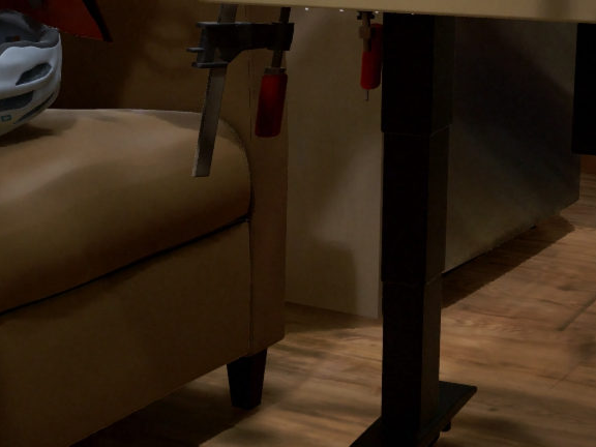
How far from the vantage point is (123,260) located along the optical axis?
202.4 cm

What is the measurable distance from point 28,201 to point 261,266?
519 millimetres

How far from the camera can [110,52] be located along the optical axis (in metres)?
2.345

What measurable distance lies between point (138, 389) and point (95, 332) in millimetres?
134

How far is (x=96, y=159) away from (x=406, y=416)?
0.532 metres

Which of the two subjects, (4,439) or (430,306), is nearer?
(4,439)

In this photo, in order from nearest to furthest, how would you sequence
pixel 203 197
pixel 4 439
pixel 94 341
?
pixel 4 439 → pixel 94 341 → pixel 203 197

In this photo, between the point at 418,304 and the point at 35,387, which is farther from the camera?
the point at 418,304

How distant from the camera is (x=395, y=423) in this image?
6.868 feet

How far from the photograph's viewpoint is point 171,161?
2111mm

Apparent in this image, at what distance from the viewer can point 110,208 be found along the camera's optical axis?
1.981 metres

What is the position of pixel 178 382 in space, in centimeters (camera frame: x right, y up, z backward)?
(-16.6, -22.1, -217.5)

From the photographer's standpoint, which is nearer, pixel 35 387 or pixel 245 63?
pixel 35 387

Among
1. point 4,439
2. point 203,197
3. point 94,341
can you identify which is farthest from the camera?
point 203,197

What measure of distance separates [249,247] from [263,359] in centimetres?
21.1

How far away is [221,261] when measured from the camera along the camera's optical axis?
2.224 meters

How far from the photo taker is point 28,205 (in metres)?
1.875

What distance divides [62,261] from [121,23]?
542 millimetres

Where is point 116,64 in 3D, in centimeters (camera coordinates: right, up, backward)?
(-27.3, 23.9, -234.4)

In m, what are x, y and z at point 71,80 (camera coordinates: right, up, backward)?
(-0.348, 0.221, -2.399)

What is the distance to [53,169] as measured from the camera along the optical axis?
6.350 feet

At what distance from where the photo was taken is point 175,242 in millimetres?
2121

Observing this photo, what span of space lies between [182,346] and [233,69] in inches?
15.74
